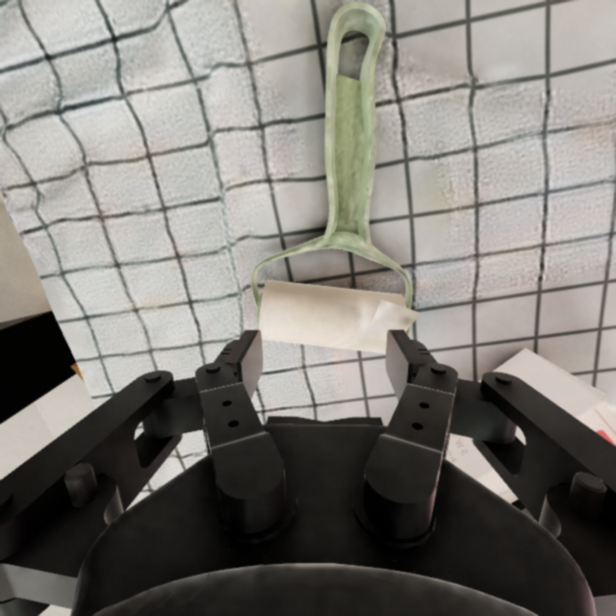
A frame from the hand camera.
(1) Checking: how far is the point at (x=33, y=388) from my camera right now (mm)?
Solution: 892
(2) Check whether the distance from the camera to the point at (x=258, y=173) is below 330 millimeters. True or false?
Solution: True
(3) Looking at this photo, what's the depth of the lint roller at pixel (x=333, y=308) (mm)?
Solution: 216
(4) Estimate the distance that separates the lint roller at pixel (x=333, y=308) and the point at (x=258, y=173). Use mm.
Solution: 113
